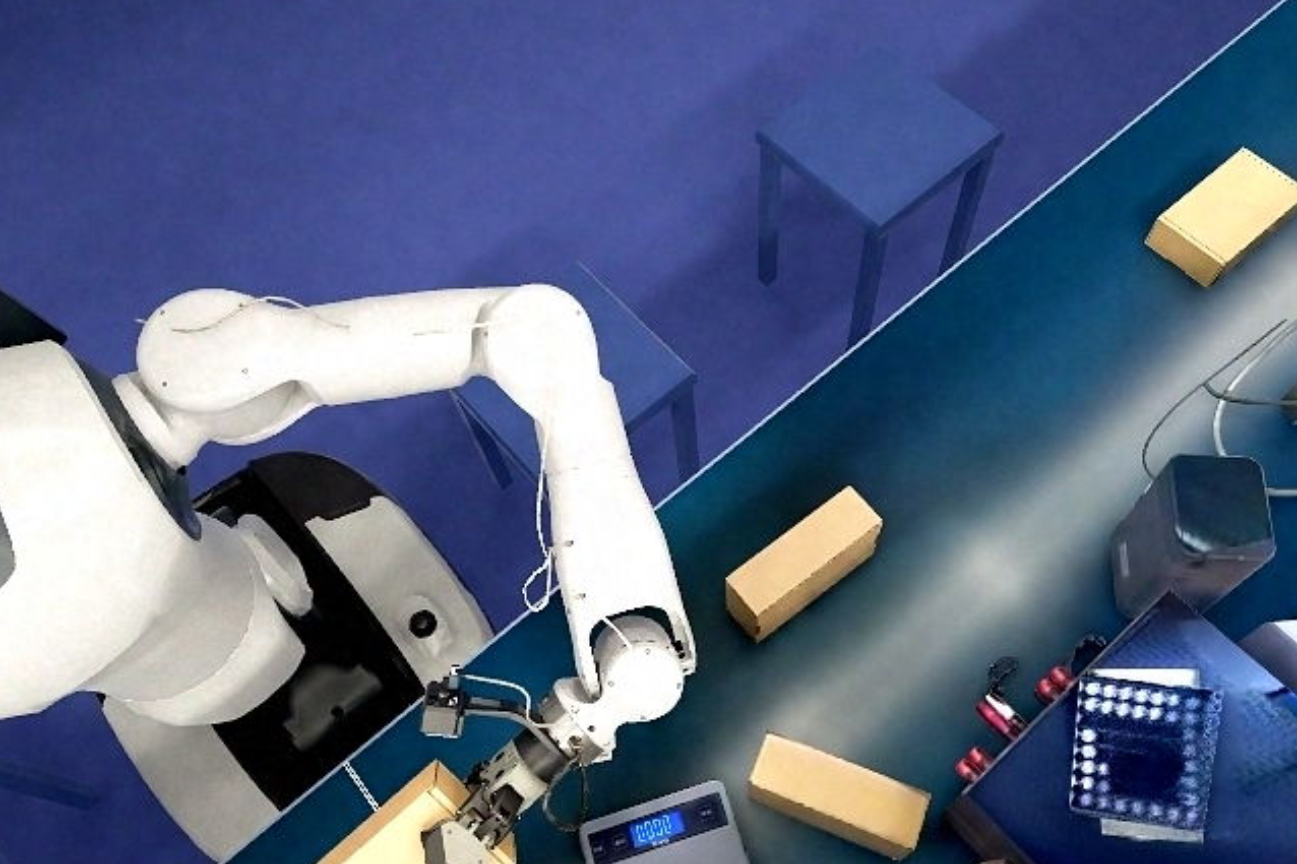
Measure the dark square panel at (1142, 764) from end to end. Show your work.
Actual size ~ 14.6 cm
Edge pixels: (1136, 823), (1152, 681)
Size in pixels = sqrt((1152 - 1136)**2 + (823 - 681)**2) = 143 px
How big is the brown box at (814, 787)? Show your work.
Actual size ~ 18.4 cm
Edge pixels: (754, 764), (920, 829)
Size in pixels = sqrt((920 - 754)**2 + (829 - 764)**2) = 178 px
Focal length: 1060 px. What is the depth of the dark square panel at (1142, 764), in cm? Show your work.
Depth = focal length * actual size / size in pixels = 1060 * 14.6 / 143 = 108.2 cm
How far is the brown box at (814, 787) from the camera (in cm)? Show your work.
Depth = focal length * actual size / size in pixels = 1060 * 18.4 / 178 = 109.6 cm
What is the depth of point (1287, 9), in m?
1.702
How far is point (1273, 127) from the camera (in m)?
1.603
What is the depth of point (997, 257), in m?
1.537
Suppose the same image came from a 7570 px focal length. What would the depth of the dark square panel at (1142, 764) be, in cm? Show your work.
Depth = focal length * actual size / size in pixels = 7570 * 14.6 / 143 = 772.9 cm
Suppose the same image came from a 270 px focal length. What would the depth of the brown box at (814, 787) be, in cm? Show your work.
Depth = focal length * actual size / size in pixels = 270 * 18.4 / 178 = 27.9 cm
